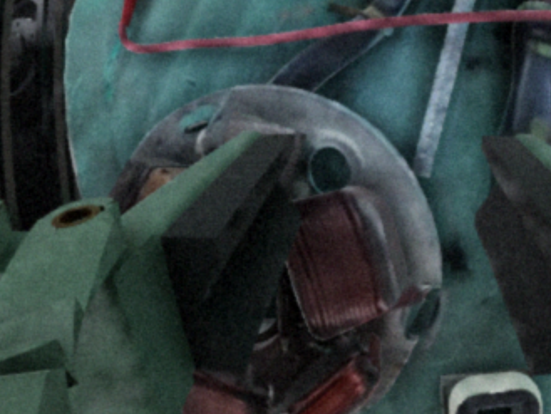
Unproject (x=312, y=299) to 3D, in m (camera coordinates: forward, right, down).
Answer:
(0.110, 0.009, 0.023)

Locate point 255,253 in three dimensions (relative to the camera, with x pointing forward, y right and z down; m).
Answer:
(0.077, -0.004, 0.008)

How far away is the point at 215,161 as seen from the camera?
79 millimetres

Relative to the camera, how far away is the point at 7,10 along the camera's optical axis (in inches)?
12.91

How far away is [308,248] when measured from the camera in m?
0.110

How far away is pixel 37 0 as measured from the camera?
0.397 metres

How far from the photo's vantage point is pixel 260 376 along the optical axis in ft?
0.407

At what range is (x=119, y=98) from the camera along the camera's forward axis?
0.576 ft

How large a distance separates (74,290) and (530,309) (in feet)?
0.192

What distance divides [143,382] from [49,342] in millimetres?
25

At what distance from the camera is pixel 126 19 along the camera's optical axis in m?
0.167

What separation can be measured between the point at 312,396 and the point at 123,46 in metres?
0.151

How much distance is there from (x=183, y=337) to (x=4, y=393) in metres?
0.038

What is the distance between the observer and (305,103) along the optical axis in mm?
134

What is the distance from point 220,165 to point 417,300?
0.275 ft

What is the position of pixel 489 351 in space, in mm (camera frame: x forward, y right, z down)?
(136, 72, 50)

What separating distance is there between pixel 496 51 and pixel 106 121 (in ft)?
0.495

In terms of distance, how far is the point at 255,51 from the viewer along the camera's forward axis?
15.6 centimetres
